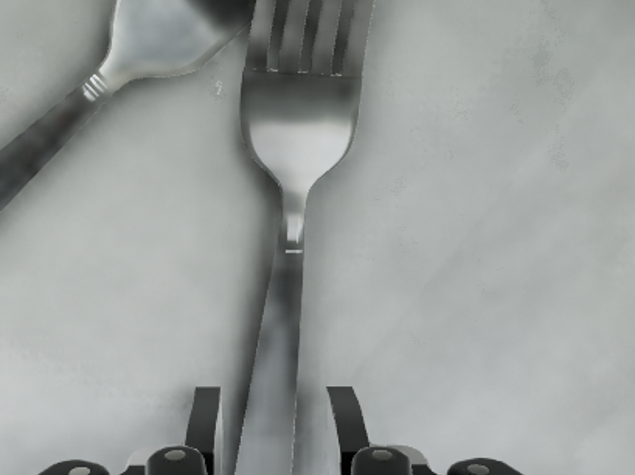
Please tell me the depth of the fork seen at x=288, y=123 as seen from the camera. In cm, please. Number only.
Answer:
18.1
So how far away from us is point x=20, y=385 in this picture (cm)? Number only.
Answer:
19.7
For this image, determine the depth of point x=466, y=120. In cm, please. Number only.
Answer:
19.7
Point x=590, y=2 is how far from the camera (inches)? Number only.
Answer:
7.6
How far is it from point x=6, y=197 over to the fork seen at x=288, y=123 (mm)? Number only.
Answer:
66
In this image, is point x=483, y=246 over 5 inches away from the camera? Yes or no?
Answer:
Yes
